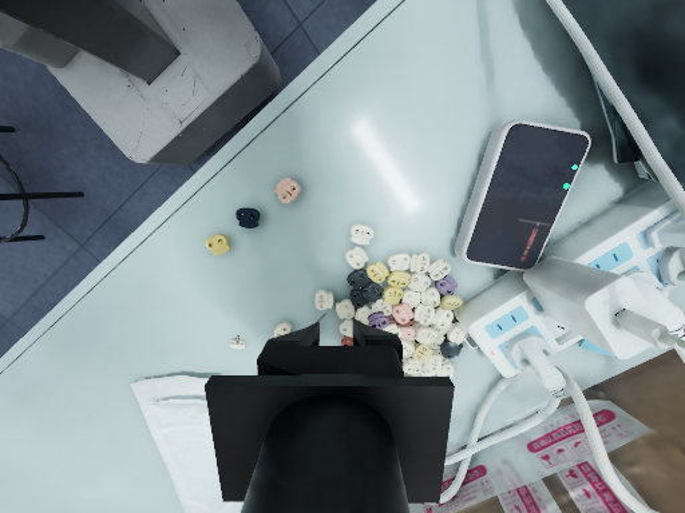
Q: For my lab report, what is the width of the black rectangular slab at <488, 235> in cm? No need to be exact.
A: about 7 cm
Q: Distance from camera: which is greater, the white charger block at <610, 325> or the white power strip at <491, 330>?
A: the white power strip
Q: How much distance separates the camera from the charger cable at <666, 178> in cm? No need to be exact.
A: about 9 cm
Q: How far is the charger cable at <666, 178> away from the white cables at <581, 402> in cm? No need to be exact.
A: about 16 cm
